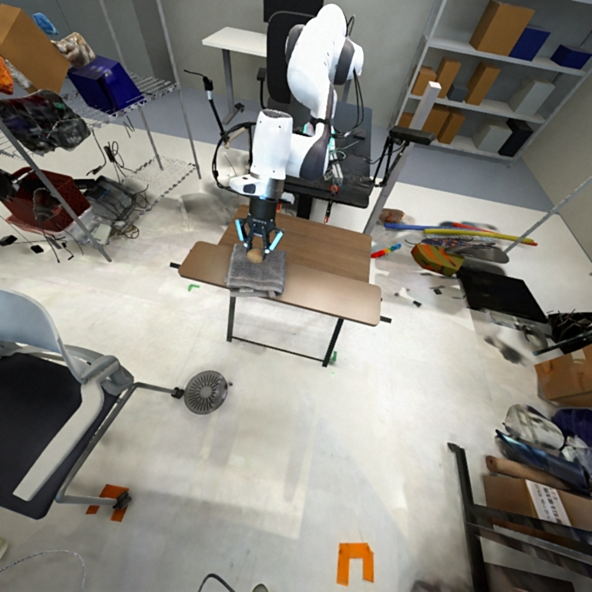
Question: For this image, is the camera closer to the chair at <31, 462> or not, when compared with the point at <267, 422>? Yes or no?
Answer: yes

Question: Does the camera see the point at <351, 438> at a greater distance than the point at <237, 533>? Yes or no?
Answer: yes

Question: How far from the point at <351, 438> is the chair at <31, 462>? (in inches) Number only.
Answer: 49.1

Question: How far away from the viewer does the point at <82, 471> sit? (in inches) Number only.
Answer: 43.1

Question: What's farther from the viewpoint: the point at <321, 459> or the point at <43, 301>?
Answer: point at <43, 301>

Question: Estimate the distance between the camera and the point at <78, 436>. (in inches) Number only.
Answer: 24.5

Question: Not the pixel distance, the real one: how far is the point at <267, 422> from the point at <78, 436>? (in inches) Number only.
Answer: 32.8

